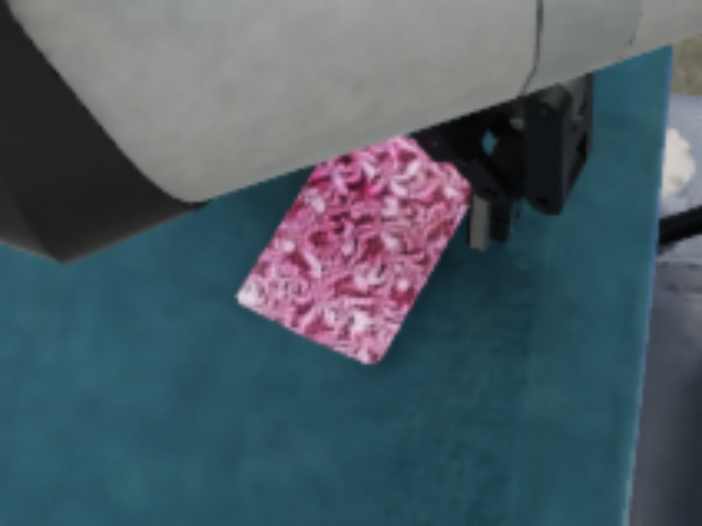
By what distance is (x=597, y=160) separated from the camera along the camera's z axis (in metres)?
0.585

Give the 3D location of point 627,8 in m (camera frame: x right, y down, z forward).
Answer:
(0.047, -0.043, 0.273)

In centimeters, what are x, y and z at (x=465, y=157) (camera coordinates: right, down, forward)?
(3.5, -3.2, 49.4)

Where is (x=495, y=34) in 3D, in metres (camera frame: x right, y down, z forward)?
(0.024, -0.038, 0.267)

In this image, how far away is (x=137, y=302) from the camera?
56.6 cm

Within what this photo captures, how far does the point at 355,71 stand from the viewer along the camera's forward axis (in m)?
0.261

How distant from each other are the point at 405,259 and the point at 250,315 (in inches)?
2.27

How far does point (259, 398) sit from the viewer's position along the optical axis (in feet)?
1.795

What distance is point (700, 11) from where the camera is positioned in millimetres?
283

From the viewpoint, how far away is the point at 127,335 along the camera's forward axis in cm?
56.0

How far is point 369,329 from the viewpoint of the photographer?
0.556m

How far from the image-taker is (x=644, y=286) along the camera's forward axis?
22.10 inches

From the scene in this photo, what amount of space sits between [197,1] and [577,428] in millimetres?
323

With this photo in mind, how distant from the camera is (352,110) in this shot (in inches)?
10.60
